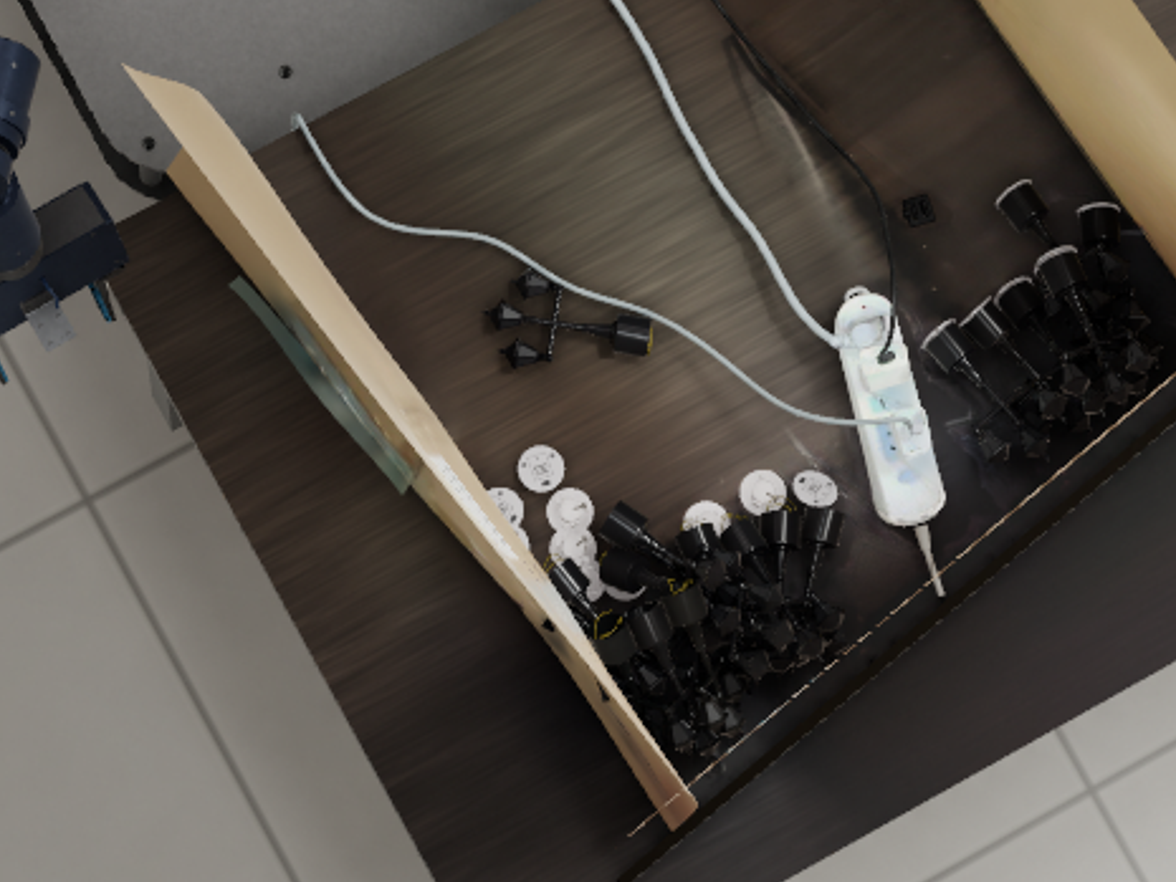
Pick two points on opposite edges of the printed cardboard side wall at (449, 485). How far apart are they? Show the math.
Real span ≈ 75.8 cm
Endpoints: (138, 70), (693, 810)
Span in the image = √((693 - 138)² + (810 - 70)²) = 925 px
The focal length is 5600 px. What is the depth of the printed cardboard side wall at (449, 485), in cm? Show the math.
Distance = focal length · real span / span in the image = 5600 · 75.8 / 925 = 458.9 cm
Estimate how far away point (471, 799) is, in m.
4.620
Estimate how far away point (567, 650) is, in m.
4.614
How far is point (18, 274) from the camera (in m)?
4.336
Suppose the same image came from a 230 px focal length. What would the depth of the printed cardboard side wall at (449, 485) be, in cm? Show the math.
Distance = focal length · real span / span in the image = 230 · 75.8 / 925 = 18.8 cm
